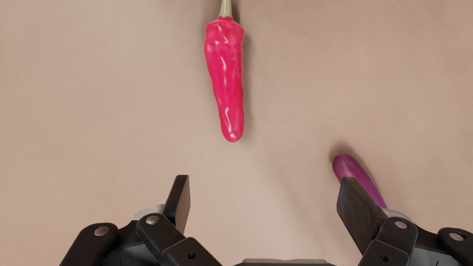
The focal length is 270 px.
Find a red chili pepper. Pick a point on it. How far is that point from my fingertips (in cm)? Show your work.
Where the fingertips would meet: pixel (260, 178), depth ≈ 16.7 cm
Red chili pepper: pixel (222, 48), depth ≈ 28.2 cm
Forward = object depth - fingertip depth = 28.2 - 16.7 = 11.5 cm
Right of the fingertips ≈ -2.9 cm
Down from the fingertips ≈ -11.6 cm
Straight-line distance = sqrt(forward^2 + right^2 + down^2) = sqrt(11.5^2 + (-2.9)^2 + (-11.6)^2) = 16.6 cm
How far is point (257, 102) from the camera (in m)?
0.344
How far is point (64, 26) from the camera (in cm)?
31.1
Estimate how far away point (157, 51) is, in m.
0.322
